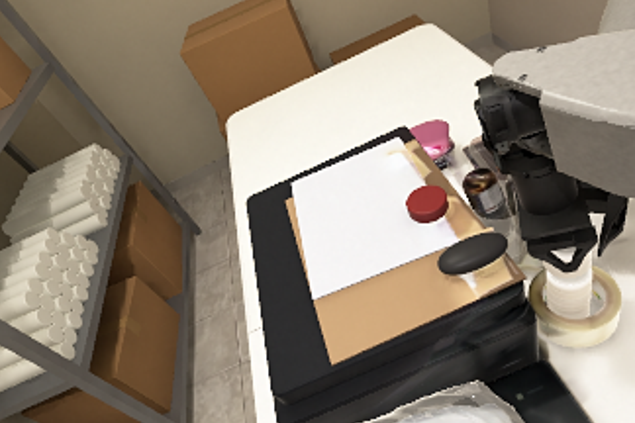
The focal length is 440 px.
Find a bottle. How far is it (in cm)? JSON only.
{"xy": [483, 196], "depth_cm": 60.8}
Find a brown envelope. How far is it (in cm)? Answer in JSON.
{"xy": [343, 314], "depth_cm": 55.8}
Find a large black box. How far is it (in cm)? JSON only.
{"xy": [447, 347], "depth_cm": 52.6}
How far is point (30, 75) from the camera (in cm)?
163.2
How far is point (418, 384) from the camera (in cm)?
55.0
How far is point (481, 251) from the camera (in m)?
0.518
